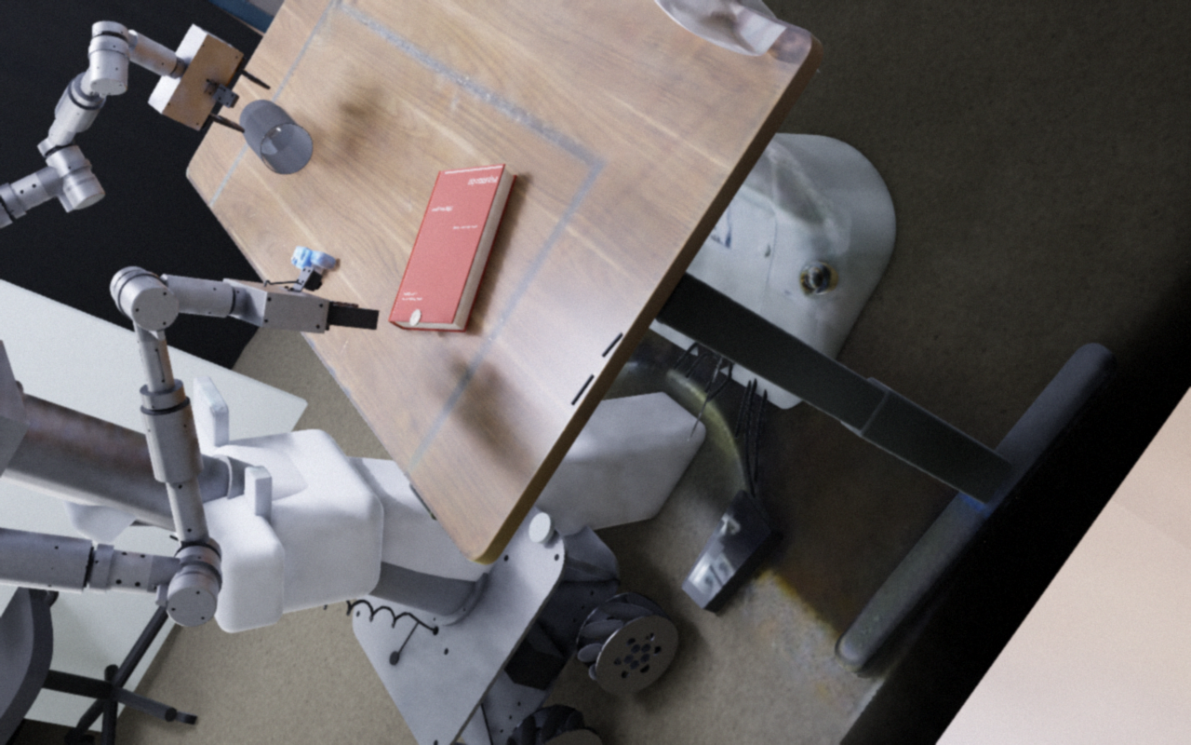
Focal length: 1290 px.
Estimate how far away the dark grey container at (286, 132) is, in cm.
228.2
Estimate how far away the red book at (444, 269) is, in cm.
180.5
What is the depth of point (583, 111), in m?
1.751
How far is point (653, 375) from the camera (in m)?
2.769
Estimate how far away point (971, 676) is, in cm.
201.6
